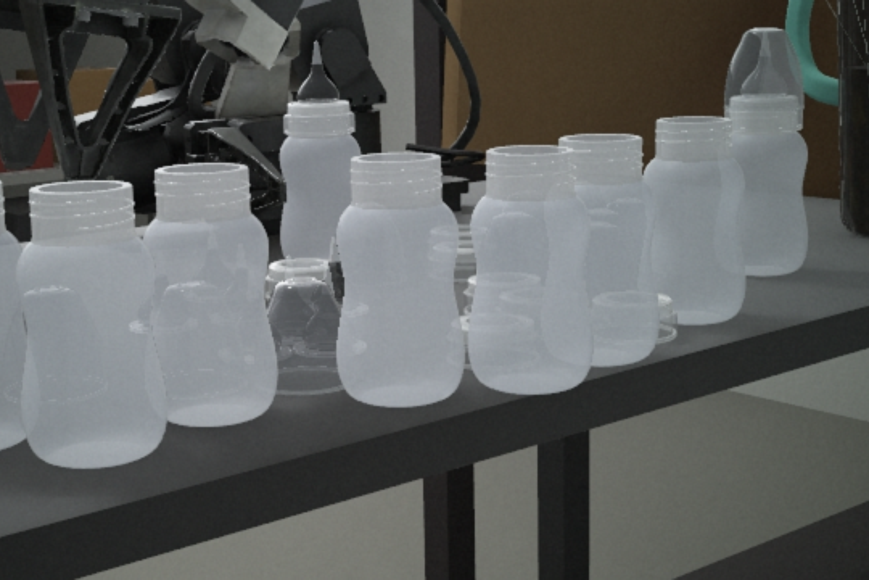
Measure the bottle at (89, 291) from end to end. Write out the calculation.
Real size ≈ 10.7 cm
Endpoints: (85, 180), (96, 468)
Size in pixels = sqrt((96 - 85)^2 + (468 - 180)^2) = 288 px
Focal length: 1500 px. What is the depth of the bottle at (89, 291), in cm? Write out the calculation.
Depth = focal length * real size / size in pixels = 1500 * 10.7 / 288 = 55.7 cm
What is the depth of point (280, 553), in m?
2.502
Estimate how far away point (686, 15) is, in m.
1.267
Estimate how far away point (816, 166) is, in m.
1.179
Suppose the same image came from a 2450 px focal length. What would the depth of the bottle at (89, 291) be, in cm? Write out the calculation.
Depth = focal length * real size / size in pixels = 2450 * 10.7 / 288 = 91.0 cm
